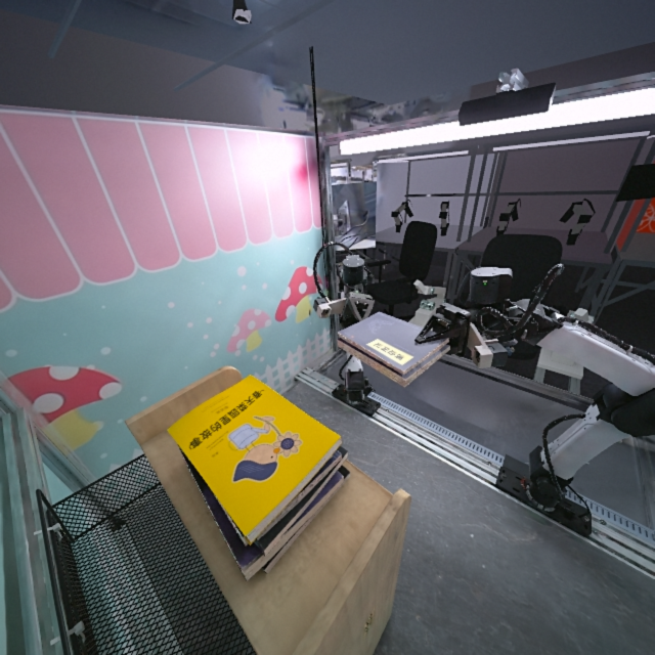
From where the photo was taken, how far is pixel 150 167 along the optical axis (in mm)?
600

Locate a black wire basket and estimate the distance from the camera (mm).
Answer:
[79, 593], 330 mm

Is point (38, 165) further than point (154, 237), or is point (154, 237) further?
point (154, 237)

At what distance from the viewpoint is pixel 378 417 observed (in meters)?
0.996

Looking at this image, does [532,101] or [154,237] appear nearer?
[532,101]

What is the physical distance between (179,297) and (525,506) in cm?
110.3

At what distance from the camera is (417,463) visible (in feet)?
2.713

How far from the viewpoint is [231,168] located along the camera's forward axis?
0.733 metres

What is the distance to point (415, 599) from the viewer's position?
566mm

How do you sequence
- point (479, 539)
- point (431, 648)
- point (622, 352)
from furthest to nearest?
point (479, 539)
point (431, 648)
point (622, 352)

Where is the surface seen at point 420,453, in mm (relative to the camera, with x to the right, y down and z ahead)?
(302, 412, 853)

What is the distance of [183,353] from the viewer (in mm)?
785

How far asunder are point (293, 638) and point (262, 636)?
0.029 meters

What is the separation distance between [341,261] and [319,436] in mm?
1196

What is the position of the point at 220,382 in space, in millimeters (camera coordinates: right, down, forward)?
(-214, 109, 523)

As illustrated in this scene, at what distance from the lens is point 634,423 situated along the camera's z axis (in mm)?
478

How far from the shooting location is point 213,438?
0.350m

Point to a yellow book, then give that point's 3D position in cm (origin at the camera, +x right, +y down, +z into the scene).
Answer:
(251, 427), at (-10.7, 14.0, 36.8)

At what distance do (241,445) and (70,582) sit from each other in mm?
244
